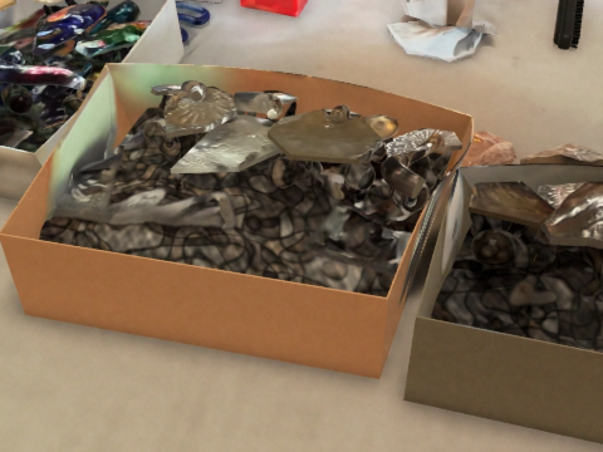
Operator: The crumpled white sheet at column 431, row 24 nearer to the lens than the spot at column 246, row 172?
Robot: nope
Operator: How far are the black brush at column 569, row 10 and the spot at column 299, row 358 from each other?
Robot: 59.8 cm
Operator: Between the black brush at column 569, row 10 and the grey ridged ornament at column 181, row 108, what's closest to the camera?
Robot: the grey ridged ornament
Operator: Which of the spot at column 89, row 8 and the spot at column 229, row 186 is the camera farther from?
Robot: the spot at column 89, row 8
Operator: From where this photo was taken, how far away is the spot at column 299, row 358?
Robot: 83.1 cm
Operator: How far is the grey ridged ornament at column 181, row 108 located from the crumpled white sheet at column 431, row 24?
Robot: 38.6 cm
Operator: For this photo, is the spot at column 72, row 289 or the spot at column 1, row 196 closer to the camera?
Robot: the spot at column 72, row 289
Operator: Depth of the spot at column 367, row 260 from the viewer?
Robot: 83.8 cm
